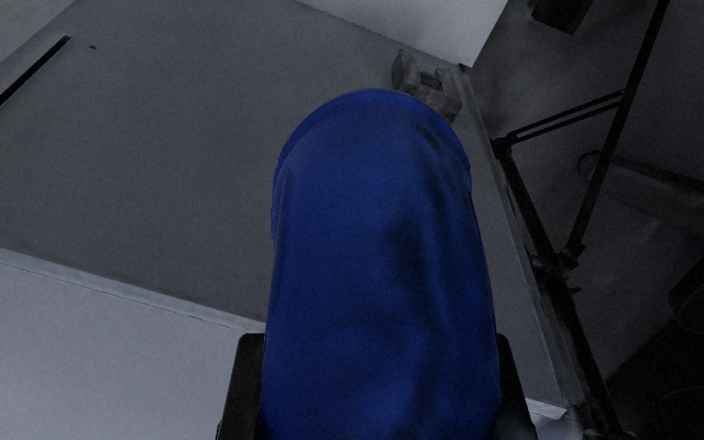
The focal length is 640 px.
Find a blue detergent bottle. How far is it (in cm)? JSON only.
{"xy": [406, 248], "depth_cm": 11.6}
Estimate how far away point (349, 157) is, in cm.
13.3
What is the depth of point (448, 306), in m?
0.111
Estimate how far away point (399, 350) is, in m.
0.100
